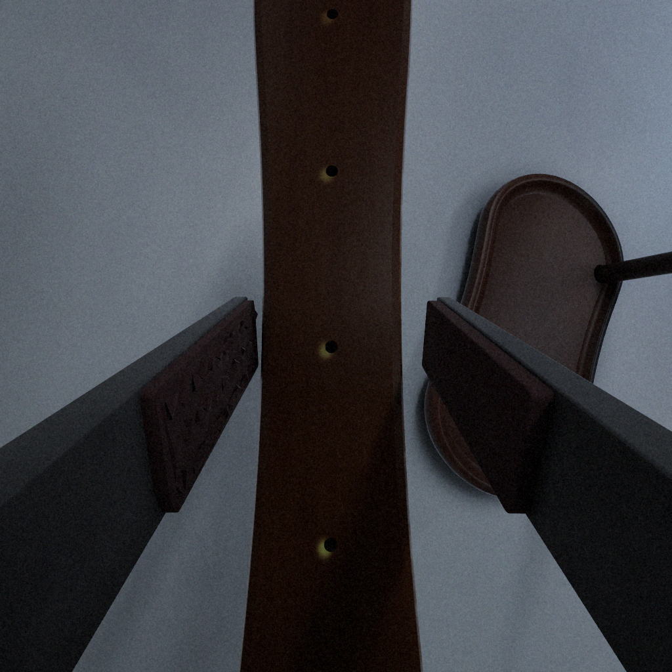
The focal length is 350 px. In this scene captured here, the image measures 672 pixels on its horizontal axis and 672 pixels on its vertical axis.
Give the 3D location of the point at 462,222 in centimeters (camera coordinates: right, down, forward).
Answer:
(9.6, -8.6, 26.5)

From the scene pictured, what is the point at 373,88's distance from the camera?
0.314ft

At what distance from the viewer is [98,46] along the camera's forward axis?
202mm

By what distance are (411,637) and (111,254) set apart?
0.219 metres

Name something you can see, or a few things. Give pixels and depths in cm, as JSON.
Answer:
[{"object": "brown wooden board", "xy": [318, 405], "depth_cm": 8.6}, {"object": "brown wooden dowel", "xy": [663, 262], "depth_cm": 24.0}]

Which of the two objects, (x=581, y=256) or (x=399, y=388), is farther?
(x=581, y=256)

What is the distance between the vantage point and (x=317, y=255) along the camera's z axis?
0.297ft

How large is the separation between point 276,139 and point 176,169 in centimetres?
14.8

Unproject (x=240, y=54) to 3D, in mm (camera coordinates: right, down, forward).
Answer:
(-61, -181, 224)

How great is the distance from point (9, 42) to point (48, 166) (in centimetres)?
6.9

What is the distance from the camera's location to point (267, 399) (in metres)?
0.087

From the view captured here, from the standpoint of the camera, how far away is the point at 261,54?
0.319 feet

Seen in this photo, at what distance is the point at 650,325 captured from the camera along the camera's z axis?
31.5 cm

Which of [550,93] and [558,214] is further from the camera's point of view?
[550,93]

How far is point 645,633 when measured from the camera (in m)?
0.031

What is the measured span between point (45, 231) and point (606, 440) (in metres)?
0.250

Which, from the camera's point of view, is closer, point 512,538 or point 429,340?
point 429,340

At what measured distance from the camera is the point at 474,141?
272 millimetres
